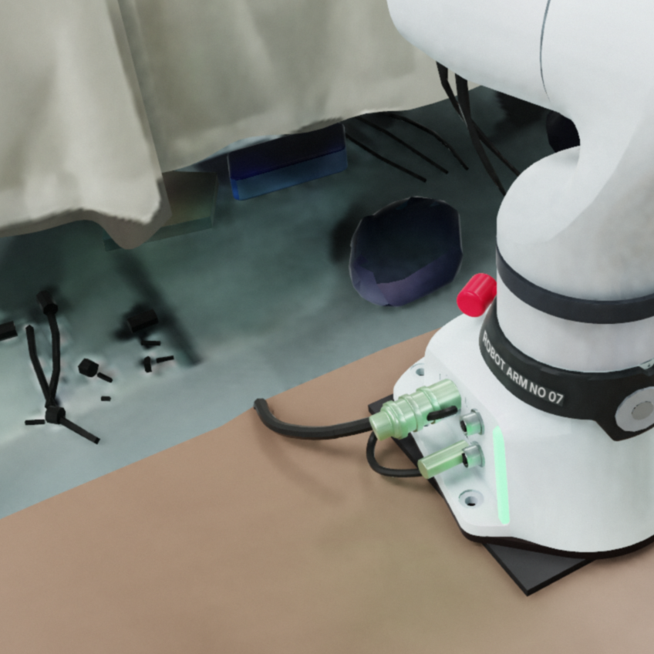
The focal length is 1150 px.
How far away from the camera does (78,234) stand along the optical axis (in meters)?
2.397

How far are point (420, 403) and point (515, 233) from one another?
0.169 m

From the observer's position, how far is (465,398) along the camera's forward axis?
0.757 m

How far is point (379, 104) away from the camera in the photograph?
1.608 metres

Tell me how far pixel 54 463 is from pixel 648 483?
52.97 inches

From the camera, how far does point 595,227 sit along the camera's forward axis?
1.916 ft

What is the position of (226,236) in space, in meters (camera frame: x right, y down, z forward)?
(-0.204, -0.184, 2.339)

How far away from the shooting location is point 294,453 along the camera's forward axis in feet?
2.758

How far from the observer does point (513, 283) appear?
64.5 cm

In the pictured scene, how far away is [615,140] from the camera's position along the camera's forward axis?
0.541 metres

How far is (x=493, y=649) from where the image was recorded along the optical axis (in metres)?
0.698

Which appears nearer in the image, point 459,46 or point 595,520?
point 459,46

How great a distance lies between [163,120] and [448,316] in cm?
80.2

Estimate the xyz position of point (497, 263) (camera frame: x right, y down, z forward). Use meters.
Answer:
(0.098, -0.037, 0.667)

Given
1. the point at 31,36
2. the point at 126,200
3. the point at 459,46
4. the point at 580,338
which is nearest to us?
the point at 459,46

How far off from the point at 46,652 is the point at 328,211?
1.711m

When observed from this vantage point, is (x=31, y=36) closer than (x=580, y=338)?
No

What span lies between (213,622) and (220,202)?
69.63 inches

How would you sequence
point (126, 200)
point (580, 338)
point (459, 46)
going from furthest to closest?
point (126, 200) > point (580, 338) > point (459, 46)

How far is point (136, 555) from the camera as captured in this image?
78.2 cm

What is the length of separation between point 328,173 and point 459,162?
0.919 feet

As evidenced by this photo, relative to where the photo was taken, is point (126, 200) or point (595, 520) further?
point (126, 200)

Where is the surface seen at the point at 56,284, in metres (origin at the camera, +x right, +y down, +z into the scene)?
(-0.532, -0.084, 2.269)
